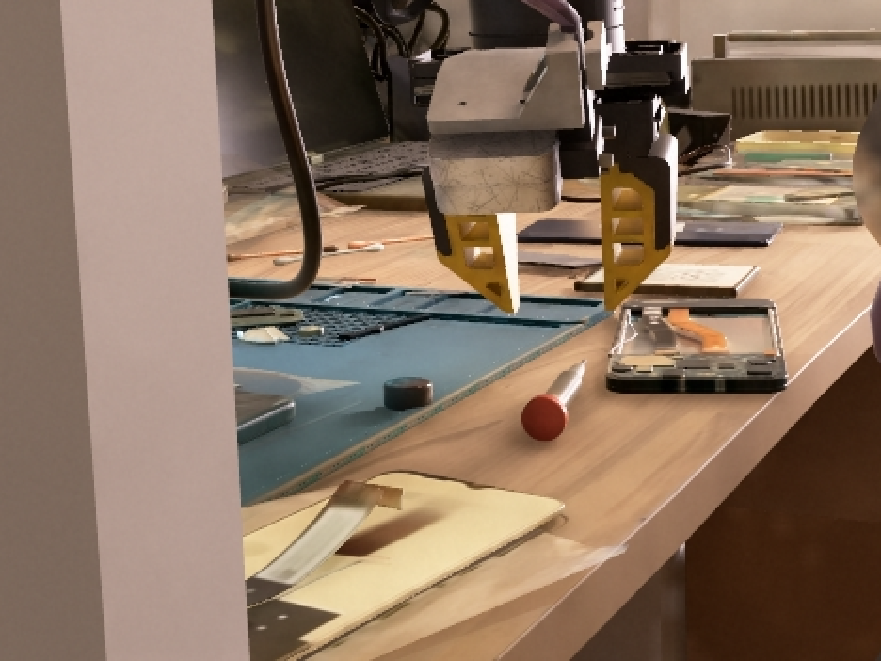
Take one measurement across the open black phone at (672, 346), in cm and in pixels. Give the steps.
Real size ≈ 7.3 cm
Edges: (611, 346), (783, 346)
Size in the image = 783 − 611 = 172 px
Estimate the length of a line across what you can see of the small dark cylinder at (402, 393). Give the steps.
Real size ≈ 1.9 cm
Edges: (384, 393), (432, 393)
Size in the image = 432 − 384 = 48 px
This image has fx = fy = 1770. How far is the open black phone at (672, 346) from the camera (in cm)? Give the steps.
Distance = focal length × real size / size in the image = 1770 × 7.3 / 172 = 75.1 cm
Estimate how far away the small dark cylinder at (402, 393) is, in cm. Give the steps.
Distance = focal length × real size / size in the image = 1770 × 1.9 / 48 = 70.1 cm
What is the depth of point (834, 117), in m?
1.405
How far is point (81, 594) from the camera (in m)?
0.301
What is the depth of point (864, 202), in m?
0.463
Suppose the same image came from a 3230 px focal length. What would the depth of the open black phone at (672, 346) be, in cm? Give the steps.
Distance = focal length × real size / size in the image = 3230 × 7.3 / 172 = 137.1 cm
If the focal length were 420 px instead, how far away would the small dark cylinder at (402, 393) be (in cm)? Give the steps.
Distance = focal length × real size / size in the image = 420 × 1.9 / 48 = 16.6 cm
